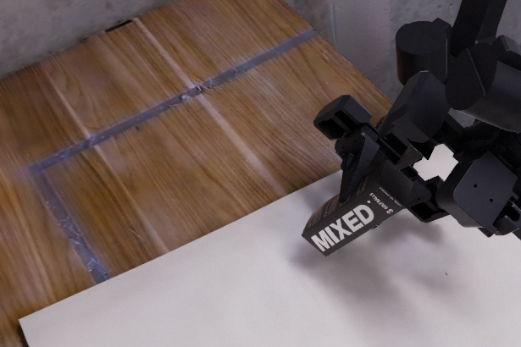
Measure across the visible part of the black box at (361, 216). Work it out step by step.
True span: about 4.5 cm
Edges: (348, 196), (371, 229)
Span in pixels = sqrt((371 - 348)^2 + (229 - 196)^2) = 40 px
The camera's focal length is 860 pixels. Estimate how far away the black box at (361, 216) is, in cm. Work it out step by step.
Depth = focal length * true span / span in pixels = 860 * 4.5 / 40 = 96.8 cm
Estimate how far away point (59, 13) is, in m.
1.359
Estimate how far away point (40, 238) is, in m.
1.151
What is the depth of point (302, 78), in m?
1.290
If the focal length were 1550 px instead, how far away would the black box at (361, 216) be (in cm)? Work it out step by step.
Depth = focal length * true span / span in pixels = 1550 * 4.5 / 40 = 174.4 cm
